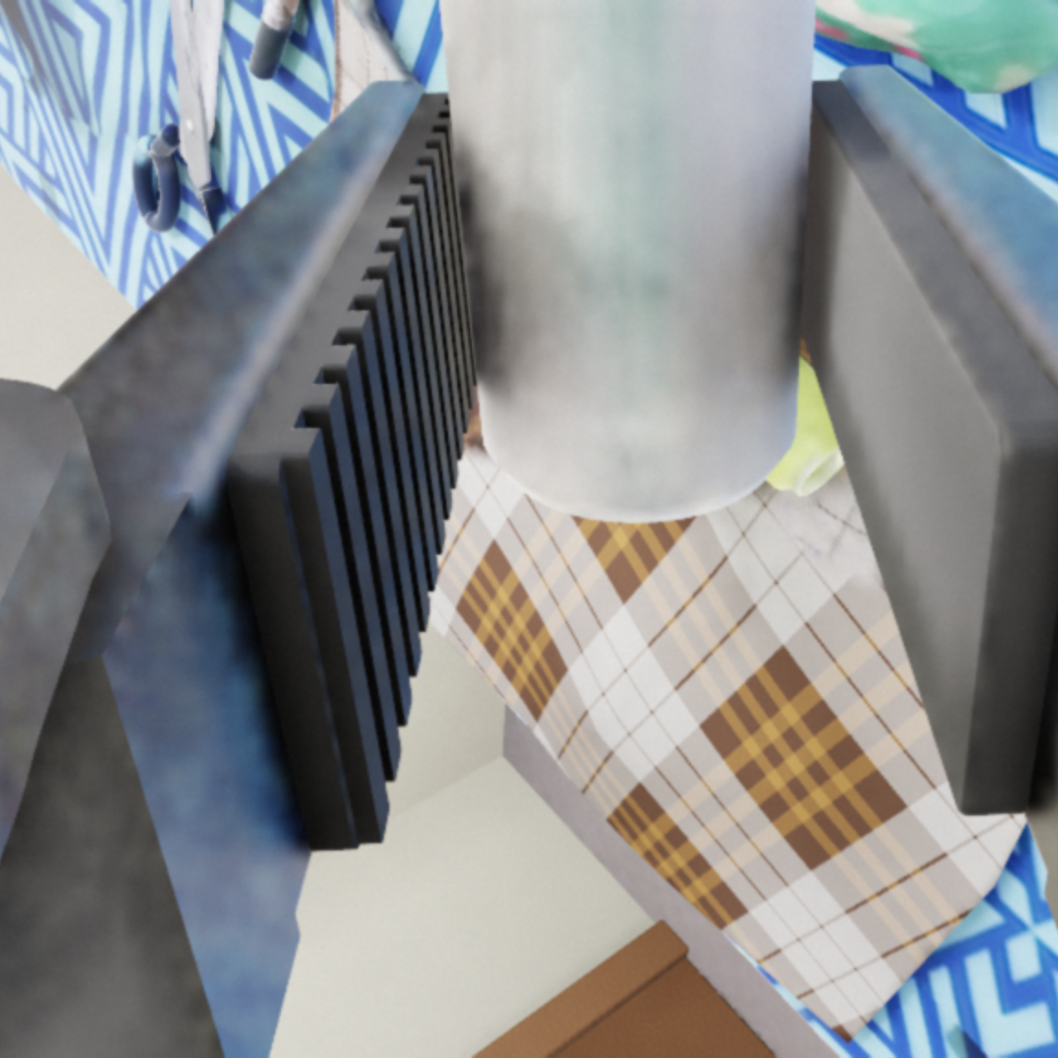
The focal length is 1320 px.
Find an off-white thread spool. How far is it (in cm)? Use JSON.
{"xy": [693, 230], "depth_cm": 8.8}
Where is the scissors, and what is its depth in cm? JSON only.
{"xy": [153, 147], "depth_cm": 52.2}
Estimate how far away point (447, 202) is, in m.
0.09
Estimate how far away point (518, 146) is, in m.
0.09
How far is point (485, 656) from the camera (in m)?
0.47
